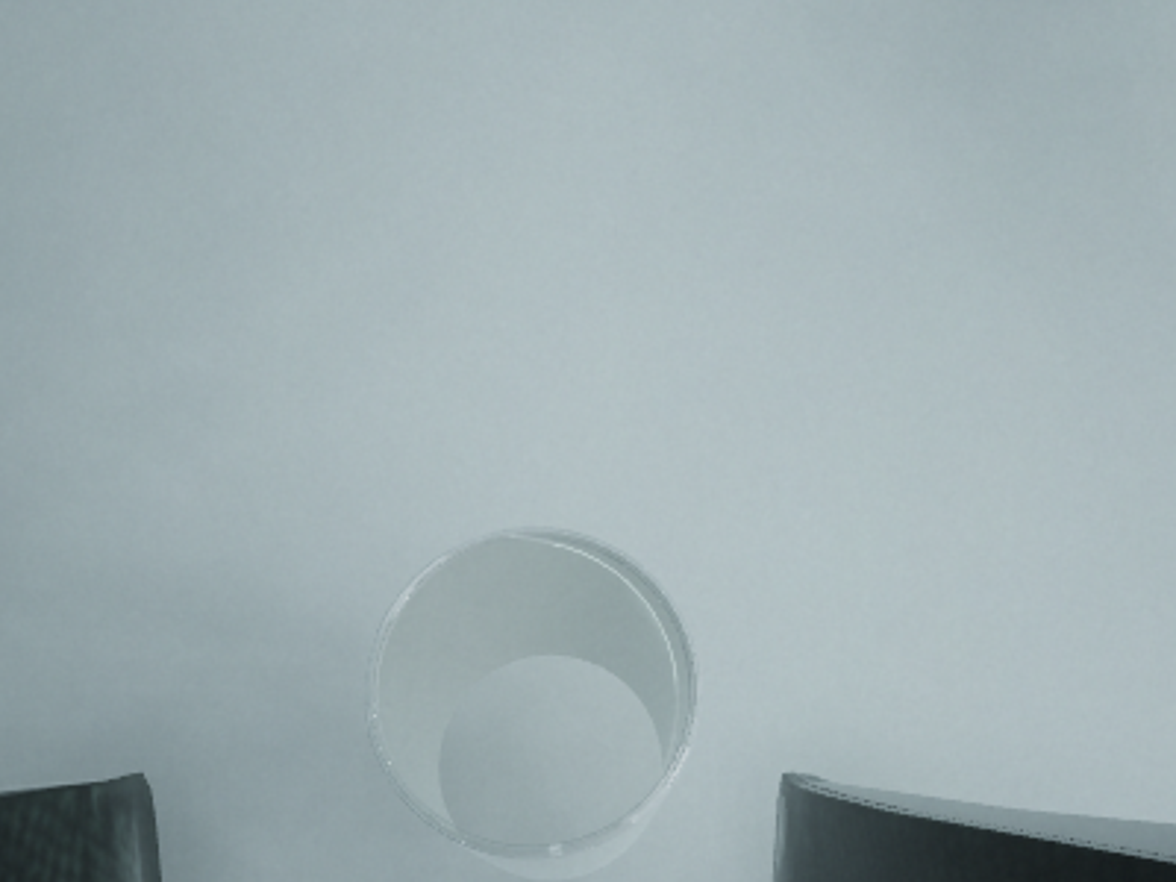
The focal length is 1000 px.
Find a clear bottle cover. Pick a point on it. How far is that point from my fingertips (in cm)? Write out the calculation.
Where the fingertips would meet: pixel (454, 853), depth ≈ 8.1 cm
Clear bottle cover: pixel (551, 671), depth ≈ 6.8 cm
Ahead = object depth − fingertip depth = 6.8 − 8.1 = -1.3 cm
Right of the fingertips ≈ 0.8 cm
Down from the fingertips ≈ -1.6 cm
Straight-line distance = √(ahead² + right² + down²) = √((-1.3)² + 0.8² + (-1.6)²) = 2.2 cm
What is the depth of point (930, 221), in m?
0.127
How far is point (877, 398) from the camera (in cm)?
11.9
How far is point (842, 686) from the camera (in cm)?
10.9
